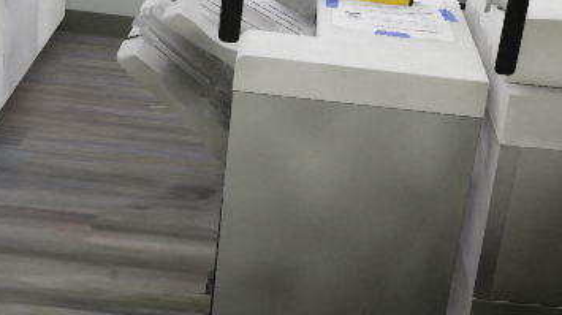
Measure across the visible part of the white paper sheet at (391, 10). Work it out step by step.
Actual span ≈ 24.5 cm
Edges: (326, 2), (457, 19)
Span in the image = √((457 - 326)² + (19 - 2)²) = 132 px
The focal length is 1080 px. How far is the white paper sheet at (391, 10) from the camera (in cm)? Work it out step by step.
Distance from the camera = focal length × actual span / span in the image = 1080 × 24.5 / 132 = 200.5 cm
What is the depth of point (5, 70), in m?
3.461
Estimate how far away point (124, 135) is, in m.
3.578
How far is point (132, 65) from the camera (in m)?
1.850
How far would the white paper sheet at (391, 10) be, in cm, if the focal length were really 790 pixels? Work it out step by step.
Distance from the camera = focal length × actual span / span in the image = 790 × 24.5 / 132 = 146.6 cm
